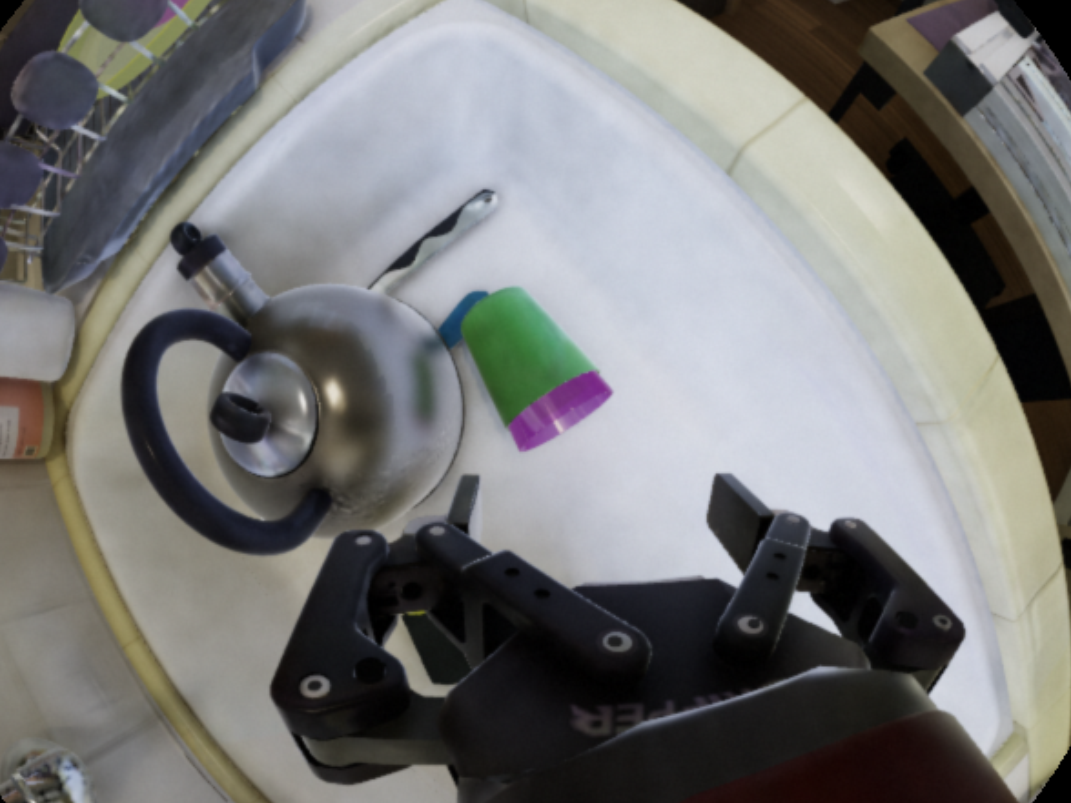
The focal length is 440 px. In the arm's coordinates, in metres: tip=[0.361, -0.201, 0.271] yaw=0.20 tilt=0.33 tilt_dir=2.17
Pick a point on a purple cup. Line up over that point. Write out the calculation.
Purple cup: pixel (560, 414)
Where the gripper would land: (587, 456)
Gap right in the image ≈ -0.018 m
Gap up in the image ≈ 0.030 m
Image right, in the arm's axes = (cos(yaw), sin(yaw)) = (cos(0.20), sin(0.20)) = (0.980, 0.199)
Image up, in the arm's axes = (-sin(yaw), cos(yaw)) = (-0.199, 0.980)
Move = gap right × image right + gap up × image up = -0.018 × (0.980, 0.199) + 0.030 × (-0.199, 0.980) = (-0.024, 0.026) m
Goal = tip + move = (0.361, -0.201) + (-0.024, 0.026) = (0.337, -0.175) m
Distance to move = √((-0.024)² + 0.026²) = 0.035 m
Lined up already (within 0.02 m)? 0.035 ≥ 0.02, so no
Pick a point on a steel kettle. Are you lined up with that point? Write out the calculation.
Steel kettle: pixel (354, 476)
Where the gripper would land: (587, 456)
Gap right in the image ≈ -0.133 m
Gap up in the image ≈ -0.007 m
Image right, in the arm's axes = (cos(yaw), sin(yaw)) = (cos(0.20), sin(0.20)) = (0.980, 0.199)
Image up, in the arm's axes = (-sin(yaw), cos(yaw)) = (-0.199, 0.980)
Move = gap right × image right + gap up × image up = -0.133 × (0.980, 0.199) + (-0.007) × (-0.199, 0.980) = (-0.129, -0.033) m
Goal = tip + move = (0.361, -0.201) + (-0.129, -0.033) = (0.232, -0.234) m
Distance to move = √((-0.129)² + (-0.033)²) = 0.133 m
Lined up (within 0.02 m)? 0.133 ≥ 0.02, so no
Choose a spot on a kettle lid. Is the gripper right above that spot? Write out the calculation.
Kettle lid: pixel (259, 399)
Where the gripper would land: (587, 456)
Gap right in the image ≈ -0.182 m
Gap up in the image ≈ 0.036 m
Image right, in the arm's axes = (cos(yaw), sin(yaw)) = (cos(0.20), sin(0.20)) = (0.980, 0.199)
Image up, in the arm's axes = (-sin(yaw), cos(yaw)) = (-0.199, 0.980)
Move = gap right × image right + gap up × image up = -0.182 × (0.980, 0.199) + 0.036 × (-0.199, 0.980) = (-0.186, -0.001) m
Goal = tip + move = (0.361, -0.201) + (-0.186, -0.001) = (0.175, -0.202) m
Distance to move = √((-0.186)² + (-0.001)²) = 0.186 m
Lined up (within 0.02 m)? 0.186 ≥ 0.02, so no
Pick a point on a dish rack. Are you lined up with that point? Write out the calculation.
Dish rack: pixel (152, 135)
Where the gripper would land: (587, 456)
Gap right in the image ≈ -0.289 m
Gap up in the image ≈ 0.222 m
Image right, in the arm's axes = (cos(yaw), sin(yaw)) = (cos(0.20), sin(0.20)) = (0.980, 0.199)
Image up, in the arm's axes = (-sin(yaw), cos(yaw)) = (-0.199, 0.980)
Move = gap right × image right + gap up × image up = -0.289 × (0.980, 0.199) + 0.222 × (-0.199, 0.980) = (-0.327, 0.160) m
Goal = tip + move = (0.361, -0.201) + (-0.327, 0.160) = (0.034, -0.041) m
Distance to move = √((-0.327)² + 0.160²) = 0.364 m
Lined up (within 0.02 m)? 0.364 ≥ 0.02, so no
